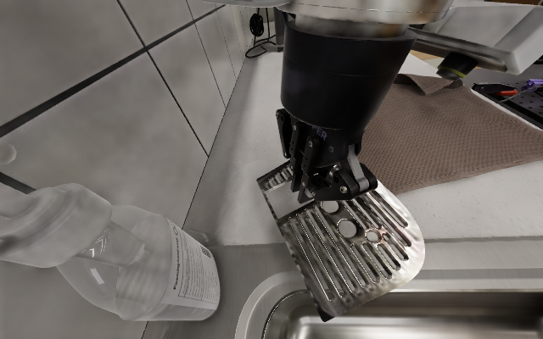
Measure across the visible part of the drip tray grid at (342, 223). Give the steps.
Actual size ≈ 13.2 cm
Edges: (288, 249), (396, 198)
Size in pixels = √((396 − 288)² + (249 − 198)²) = 119 px
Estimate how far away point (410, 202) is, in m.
0.25
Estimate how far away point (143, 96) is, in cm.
21.4
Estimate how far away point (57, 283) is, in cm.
12.5
